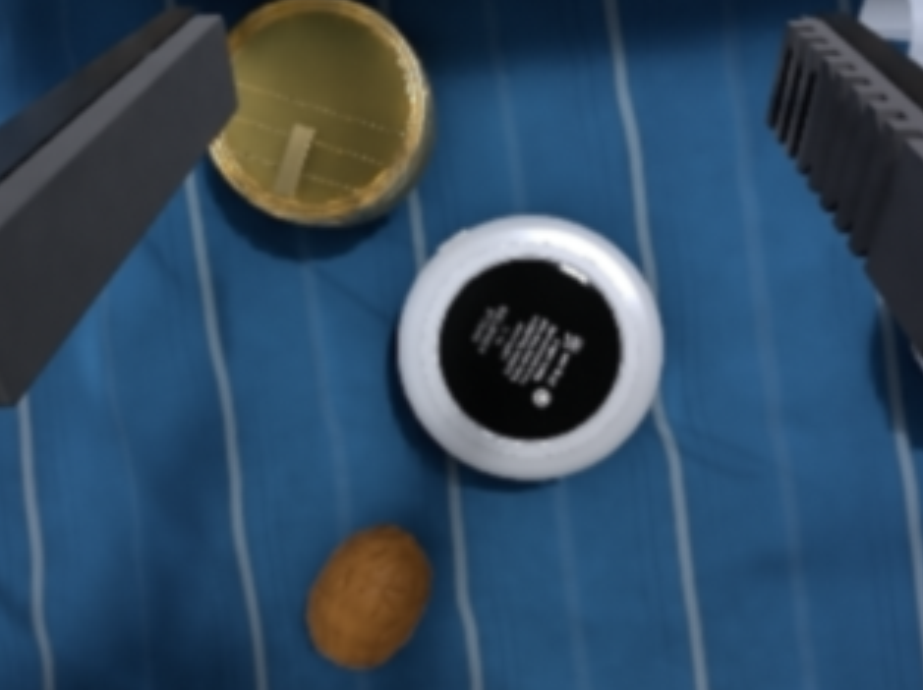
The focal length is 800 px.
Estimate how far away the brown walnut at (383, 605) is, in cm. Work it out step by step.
Real span ≈ 3.1 cm
Endpoints: (323, 569), (416, 625)
Span in pixels = √((416 - 323)² + (625 - 569)²) = 109 px
Distance from the camera = focal length · real span / span in pixels = 800 · 3.1 / 109 = 22.8 cm
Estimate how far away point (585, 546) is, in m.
0.25
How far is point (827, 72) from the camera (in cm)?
7.7
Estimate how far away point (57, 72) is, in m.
0.26
